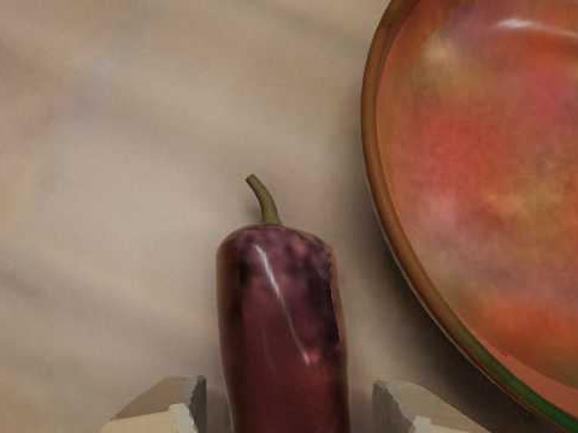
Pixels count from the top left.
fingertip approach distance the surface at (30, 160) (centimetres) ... 3.9
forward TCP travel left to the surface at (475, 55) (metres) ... 0.059
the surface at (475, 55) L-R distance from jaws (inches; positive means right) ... 3.5
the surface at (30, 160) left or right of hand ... left
